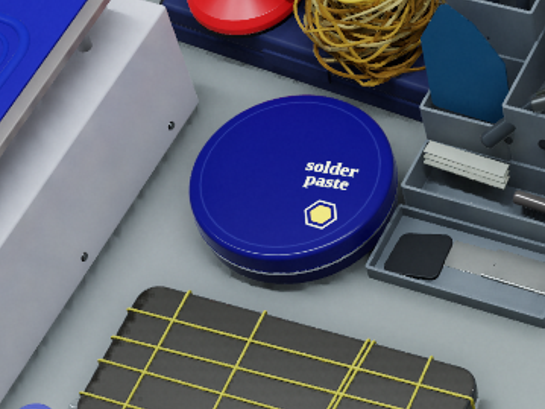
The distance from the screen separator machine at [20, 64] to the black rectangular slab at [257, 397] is 175 millimeters.
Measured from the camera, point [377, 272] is 959 millimeters away.
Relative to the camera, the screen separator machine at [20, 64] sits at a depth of 943 millimeters.
